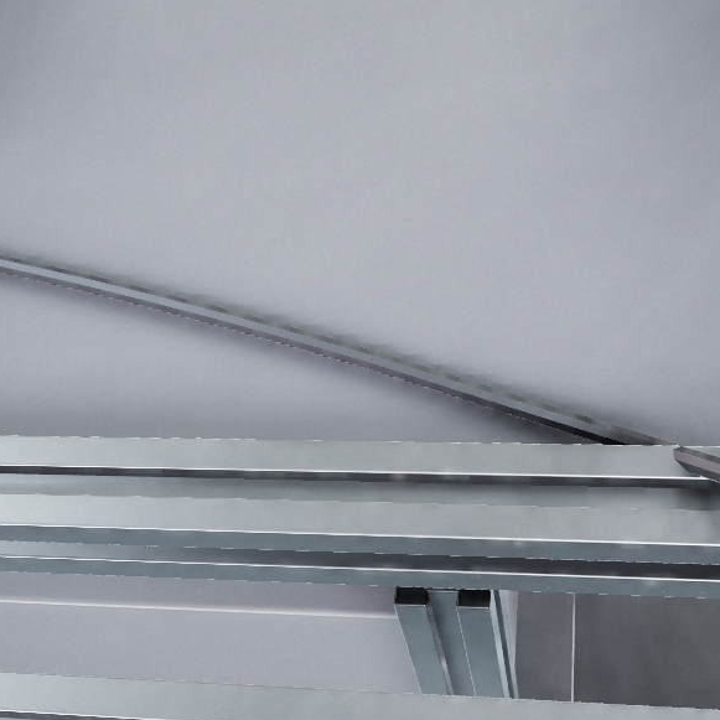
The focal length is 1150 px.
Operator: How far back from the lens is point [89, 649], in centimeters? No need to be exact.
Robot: approx. 62 centimetres
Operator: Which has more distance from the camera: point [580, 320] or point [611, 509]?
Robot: point [580, 320]
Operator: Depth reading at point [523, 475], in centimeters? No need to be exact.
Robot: approx. 31 centimetres
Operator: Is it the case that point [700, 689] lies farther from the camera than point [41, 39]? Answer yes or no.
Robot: yes
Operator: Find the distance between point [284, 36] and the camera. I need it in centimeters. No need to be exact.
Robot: approx. 48 centimetres
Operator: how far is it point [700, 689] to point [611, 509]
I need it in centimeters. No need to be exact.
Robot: approx. 60 centimetres
